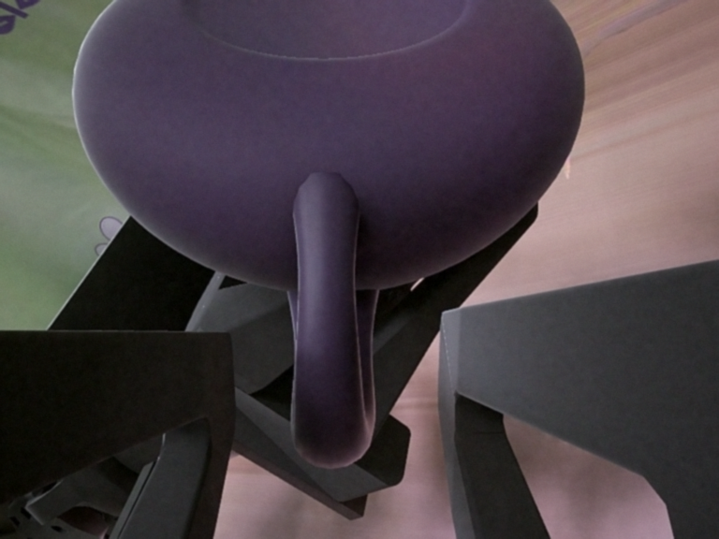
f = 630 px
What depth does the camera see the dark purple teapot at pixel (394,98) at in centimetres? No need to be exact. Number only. 9
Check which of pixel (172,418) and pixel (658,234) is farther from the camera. pixel (658,234)
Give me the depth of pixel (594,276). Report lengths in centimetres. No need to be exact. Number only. 28
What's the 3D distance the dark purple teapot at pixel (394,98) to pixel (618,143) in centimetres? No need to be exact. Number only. 24
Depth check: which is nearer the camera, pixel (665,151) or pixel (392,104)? pixel (392,104)
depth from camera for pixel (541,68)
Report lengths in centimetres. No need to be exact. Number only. 10
